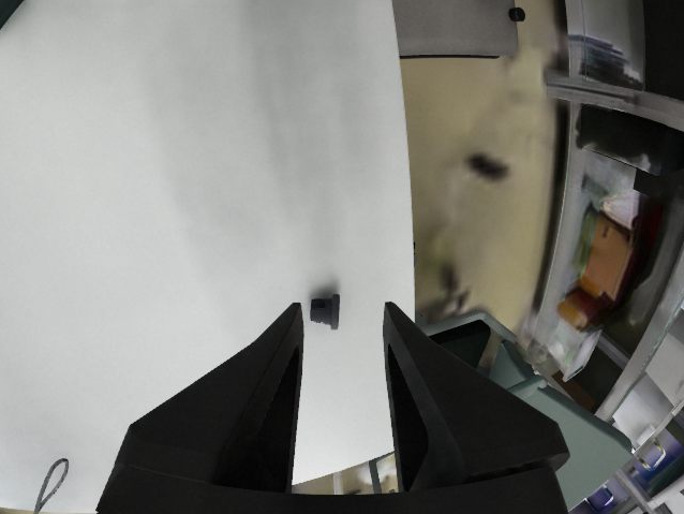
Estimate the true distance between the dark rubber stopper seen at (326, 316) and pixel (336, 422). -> 12.3 centimetres
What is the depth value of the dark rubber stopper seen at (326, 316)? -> 16.3 centimetres
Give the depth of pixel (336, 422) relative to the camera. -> 23.6 centimetres
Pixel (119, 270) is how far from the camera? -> 13.2 centimetres
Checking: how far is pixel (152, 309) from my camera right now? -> 14.6 centimetres
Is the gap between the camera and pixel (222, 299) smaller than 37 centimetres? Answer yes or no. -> yes
